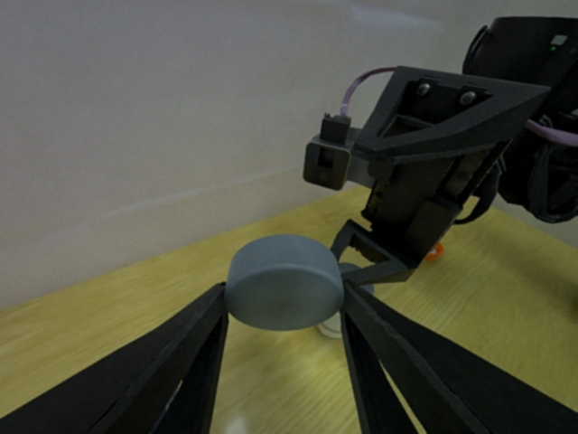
How far does the vitamin jar lid at 294,285 sit from point 458,188? No need to be exact. Tell me briefly. Answer: About 13 cm, straight-line.
which one closer to camera, point 458,188 or the vitamin jar lid at 294,285? Tell me briefly. Answer: The vitamin jar lid at 294,285 is closer.
Which one is farther, camera-wise: point 341,143 or point 520,367? Tell me briefly. Answer: Point 520,367 sits farther back.
Could you tell me how far apart point 325,127 and point 193,409 really are? No need to be exact. Tell me briefly. Answer: Looks like 19 cm.
Tell which is farther away: point 32,339 or point 325,127. Tell me briefly. Answer: Point 32,339 is further away.
What distance is point 372,119 from the camera at? No need to be exact. Tell me briefly. Answer: The camera is 10 cm from point 372,119.
Checking: how far is point 193,409 from my camera right now? No need to be exact. Tell me briefly. Answer: Roughly 7 cm from the viewpoint.
